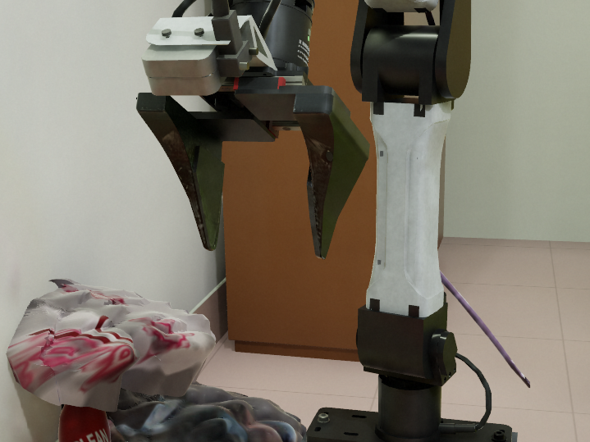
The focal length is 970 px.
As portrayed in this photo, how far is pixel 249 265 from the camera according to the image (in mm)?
2484

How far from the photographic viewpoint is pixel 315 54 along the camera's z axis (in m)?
2.307

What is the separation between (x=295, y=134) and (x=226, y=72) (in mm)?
1834

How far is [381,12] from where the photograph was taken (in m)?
0.888

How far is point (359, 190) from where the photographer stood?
2.362 metres

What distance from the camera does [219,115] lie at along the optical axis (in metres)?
0.638

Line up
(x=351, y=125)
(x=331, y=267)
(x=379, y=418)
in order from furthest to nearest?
(x=331, y=267) → (x=379, y=418) → (x=351, y=125)

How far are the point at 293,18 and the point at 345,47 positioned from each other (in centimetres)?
169.4

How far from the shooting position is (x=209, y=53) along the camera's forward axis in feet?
1.739

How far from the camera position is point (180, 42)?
540 millimetres

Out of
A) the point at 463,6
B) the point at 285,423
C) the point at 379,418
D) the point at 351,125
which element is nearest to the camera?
the point at 351,125

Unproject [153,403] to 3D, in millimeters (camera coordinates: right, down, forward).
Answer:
(-255, 327, 1735)

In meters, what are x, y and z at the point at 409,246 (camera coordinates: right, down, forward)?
(0.104, 0.023, 0.876)

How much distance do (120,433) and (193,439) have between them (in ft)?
0.519

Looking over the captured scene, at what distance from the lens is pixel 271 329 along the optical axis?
251.4 centimetres

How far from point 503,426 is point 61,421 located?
88.2 centimetres

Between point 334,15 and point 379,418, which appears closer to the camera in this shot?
point 379,418

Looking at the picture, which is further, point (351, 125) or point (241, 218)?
point (241, 218)

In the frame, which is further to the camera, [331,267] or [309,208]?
[331,267]

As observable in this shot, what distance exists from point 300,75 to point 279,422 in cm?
117.8

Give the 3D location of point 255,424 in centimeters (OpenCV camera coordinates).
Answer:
(-6.9, 35.9, 170.5)

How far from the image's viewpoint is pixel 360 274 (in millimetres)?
2415

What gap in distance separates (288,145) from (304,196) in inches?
5.20
